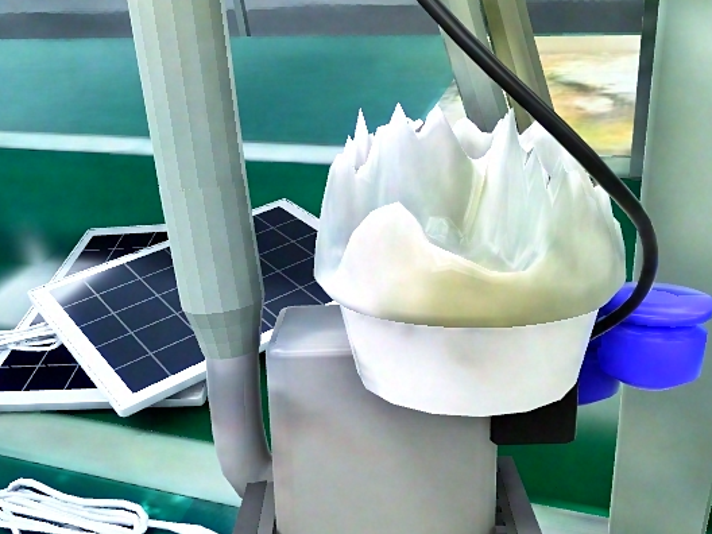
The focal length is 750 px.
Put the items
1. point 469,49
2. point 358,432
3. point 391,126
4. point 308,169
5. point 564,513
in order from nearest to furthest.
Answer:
point 469,49 < point 391,126 < point 358,432 < point 564,513 < point 308,169

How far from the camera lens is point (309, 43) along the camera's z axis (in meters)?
1.102

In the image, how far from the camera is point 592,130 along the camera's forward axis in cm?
73.5

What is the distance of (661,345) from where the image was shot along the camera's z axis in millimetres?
133

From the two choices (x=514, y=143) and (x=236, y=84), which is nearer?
(x=514, y=143)

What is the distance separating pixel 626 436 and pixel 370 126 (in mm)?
575

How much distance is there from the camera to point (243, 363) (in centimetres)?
15.0

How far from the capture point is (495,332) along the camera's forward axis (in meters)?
0.107

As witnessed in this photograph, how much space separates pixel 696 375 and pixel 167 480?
0.341m

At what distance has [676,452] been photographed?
289 mm

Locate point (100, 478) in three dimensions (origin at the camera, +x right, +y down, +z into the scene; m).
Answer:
(-0.146, 0.120, 0.427)

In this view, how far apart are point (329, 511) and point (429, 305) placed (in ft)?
0.190

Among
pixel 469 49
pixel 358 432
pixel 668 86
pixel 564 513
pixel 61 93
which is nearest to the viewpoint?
pixel 469 49

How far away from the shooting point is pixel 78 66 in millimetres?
1136

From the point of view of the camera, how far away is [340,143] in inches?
30.96

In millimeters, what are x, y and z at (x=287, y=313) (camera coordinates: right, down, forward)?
(-14, 10, 154)

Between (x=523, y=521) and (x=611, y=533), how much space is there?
0.211 meters

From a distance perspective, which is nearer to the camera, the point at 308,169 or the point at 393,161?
the point at 393,161

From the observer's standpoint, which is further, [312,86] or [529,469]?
[312,86]

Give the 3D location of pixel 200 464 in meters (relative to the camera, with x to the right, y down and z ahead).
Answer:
(-0.088, 0.112, 0.425)

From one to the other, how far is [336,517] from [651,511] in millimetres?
219

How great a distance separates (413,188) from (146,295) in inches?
17.52

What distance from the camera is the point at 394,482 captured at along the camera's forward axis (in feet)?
0.460
